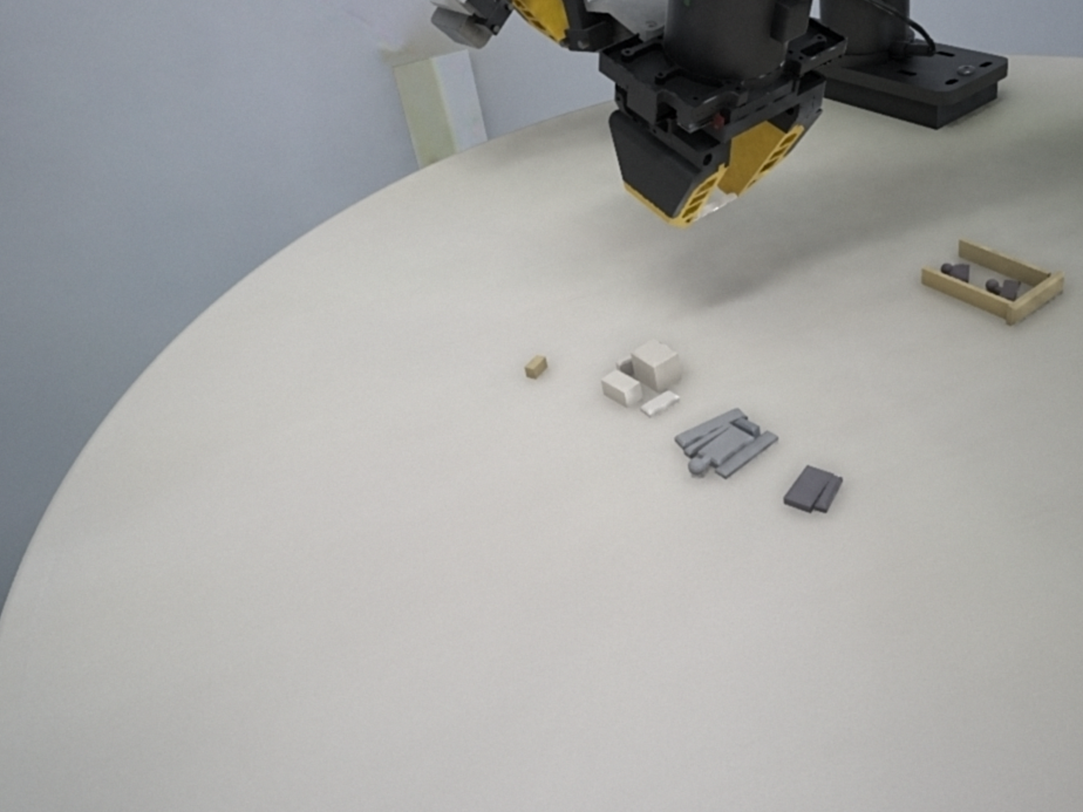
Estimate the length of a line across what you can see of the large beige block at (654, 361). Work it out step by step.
Actual span ≈ 2.4 cm
Edge pixels: (644, 344), (669, 386)
Span in the image = √((669 - 644)² + (386 - 344)²) = 49 px
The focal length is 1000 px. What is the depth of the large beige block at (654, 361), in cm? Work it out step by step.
Distance = focal length · actual span / span in the image = 1000 · 2.4 / 49 = 49.0 cm
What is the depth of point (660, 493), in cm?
42.9
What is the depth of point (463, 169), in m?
0.751
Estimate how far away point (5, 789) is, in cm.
36.0
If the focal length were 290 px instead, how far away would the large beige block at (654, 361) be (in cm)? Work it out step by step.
Distance = focal length · actual span / span in the image = 290 · 2.4 / 49 = 14.2 cm
